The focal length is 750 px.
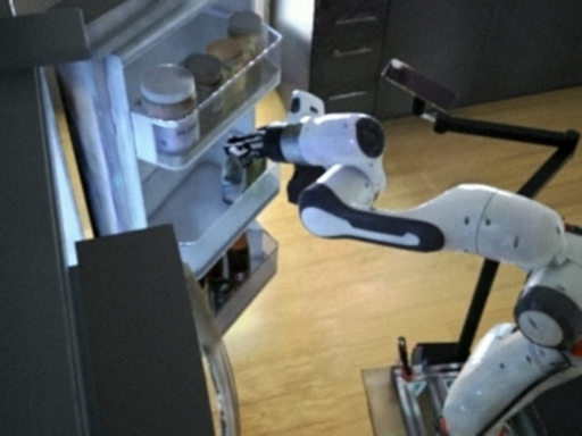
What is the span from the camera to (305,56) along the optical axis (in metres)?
3.34

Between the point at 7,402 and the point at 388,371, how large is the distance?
133.9 cm

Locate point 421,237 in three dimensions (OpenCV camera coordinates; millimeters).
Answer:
(203, 31, 1171)

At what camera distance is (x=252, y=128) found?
5.273ft

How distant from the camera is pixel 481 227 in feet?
3.74

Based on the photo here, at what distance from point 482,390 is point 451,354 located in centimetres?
56.6

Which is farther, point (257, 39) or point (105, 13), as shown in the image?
point (257, 39)

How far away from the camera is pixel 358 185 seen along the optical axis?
126.9cm

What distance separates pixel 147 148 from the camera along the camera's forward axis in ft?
4.08

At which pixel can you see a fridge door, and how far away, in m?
(146,308), 0.738 m

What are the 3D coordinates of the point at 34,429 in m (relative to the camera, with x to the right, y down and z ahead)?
(-0.218, 0.181, 0.639)

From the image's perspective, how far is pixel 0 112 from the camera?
936mm

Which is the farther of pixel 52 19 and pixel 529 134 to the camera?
pixel 529 134

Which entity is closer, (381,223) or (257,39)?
(381,223)

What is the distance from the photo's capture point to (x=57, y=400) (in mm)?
660

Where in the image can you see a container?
[164, 110]

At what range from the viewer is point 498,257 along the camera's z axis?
1.15 m

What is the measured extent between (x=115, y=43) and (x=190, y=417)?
25.90 inches

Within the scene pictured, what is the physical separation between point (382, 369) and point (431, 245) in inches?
31.01
